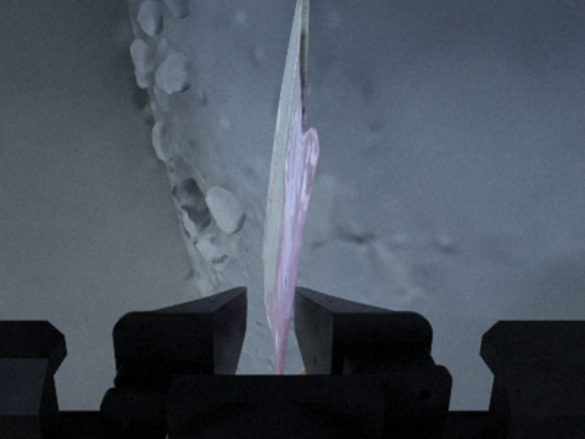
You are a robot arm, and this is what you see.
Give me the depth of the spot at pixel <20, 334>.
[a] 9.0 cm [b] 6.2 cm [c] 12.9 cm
[c]
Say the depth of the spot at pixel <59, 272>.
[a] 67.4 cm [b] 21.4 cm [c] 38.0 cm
[c]
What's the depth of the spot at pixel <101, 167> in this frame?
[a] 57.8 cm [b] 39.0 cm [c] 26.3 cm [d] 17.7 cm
[b]
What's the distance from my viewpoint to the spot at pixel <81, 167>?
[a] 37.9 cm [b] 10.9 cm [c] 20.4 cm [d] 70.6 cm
[a]
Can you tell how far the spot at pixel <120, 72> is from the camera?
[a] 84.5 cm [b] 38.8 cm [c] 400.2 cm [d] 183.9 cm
[b]
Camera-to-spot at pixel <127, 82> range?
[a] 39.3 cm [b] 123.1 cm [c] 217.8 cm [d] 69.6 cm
[a]
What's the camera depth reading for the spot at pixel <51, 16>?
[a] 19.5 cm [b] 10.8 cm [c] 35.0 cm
[c]
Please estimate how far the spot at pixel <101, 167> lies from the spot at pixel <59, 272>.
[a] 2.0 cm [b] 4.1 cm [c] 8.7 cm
[c]
